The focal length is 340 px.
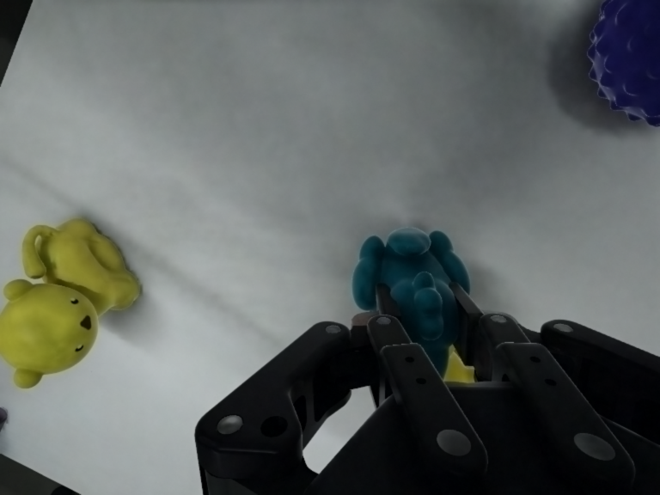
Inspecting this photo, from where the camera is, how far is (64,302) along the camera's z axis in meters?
0.177

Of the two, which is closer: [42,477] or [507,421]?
[507,421]

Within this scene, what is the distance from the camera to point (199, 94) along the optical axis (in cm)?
20.1

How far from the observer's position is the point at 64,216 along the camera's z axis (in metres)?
0.225

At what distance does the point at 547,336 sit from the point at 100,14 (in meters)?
0.269

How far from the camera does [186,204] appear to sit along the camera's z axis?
0.220 metres

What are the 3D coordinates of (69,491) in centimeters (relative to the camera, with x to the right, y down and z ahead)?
(-85.7, 80.1, 111.3)

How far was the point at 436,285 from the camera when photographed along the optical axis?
0.142 m

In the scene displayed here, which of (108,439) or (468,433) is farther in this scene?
(108,439)

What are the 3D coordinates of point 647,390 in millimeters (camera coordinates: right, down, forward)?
(83, 37, 88)

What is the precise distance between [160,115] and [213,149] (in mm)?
37

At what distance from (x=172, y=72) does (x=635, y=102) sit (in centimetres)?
23.8

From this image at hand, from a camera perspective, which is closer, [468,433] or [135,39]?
[468,433]

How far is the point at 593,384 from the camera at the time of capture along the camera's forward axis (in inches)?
4.25

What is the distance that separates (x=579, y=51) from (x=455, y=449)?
224 millimetres

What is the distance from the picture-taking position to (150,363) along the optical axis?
0.255 metres

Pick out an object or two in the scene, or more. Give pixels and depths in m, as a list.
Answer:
- yellow animal toy (45, 325): 0.167 m

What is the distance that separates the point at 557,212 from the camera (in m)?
0.212
